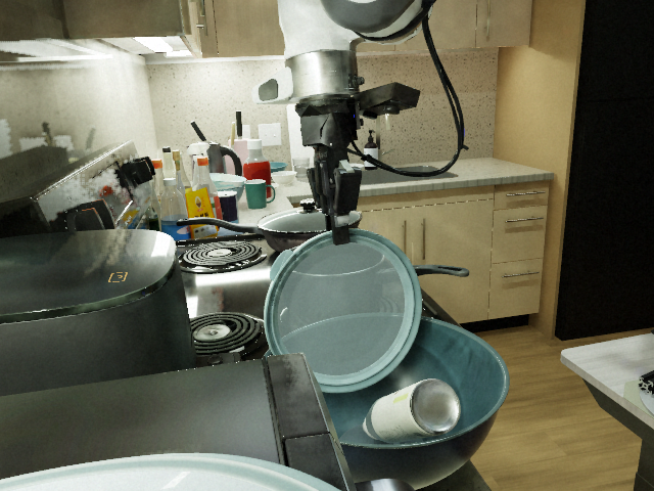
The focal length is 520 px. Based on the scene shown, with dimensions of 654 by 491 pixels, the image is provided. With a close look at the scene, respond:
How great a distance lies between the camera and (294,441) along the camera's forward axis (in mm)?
264

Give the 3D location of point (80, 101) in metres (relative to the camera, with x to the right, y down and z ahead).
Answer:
(-0.617, -0.359, 1.282)

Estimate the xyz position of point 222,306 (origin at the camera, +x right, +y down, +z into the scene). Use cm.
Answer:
(-20.4, 11.8, 100.1)

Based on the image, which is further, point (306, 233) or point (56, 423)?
point (306, 233)

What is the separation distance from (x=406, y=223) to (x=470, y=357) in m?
1.74

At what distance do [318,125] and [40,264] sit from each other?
0.33m

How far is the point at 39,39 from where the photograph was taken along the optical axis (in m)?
1.03

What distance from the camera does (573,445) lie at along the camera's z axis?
1916 millimetres

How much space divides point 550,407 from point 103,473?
2233 mm

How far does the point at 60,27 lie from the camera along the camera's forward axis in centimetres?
118.1

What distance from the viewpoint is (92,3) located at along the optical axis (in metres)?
1.23

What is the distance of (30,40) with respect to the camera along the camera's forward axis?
38.44 inches

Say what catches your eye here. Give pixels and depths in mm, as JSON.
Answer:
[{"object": "frying pan", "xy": [277, 241], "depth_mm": 1238}, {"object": "can", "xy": [436, 415], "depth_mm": 501}, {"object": "bottle", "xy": [201, 164], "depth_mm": 1512}]

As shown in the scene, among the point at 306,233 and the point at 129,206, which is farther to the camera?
the point at 306,233

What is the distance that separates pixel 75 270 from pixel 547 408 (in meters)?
2.10

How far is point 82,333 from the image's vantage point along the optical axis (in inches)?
16.39

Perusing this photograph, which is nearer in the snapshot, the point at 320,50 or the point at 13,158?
the point at 320,50

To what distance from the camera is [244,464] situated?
0.23 meters
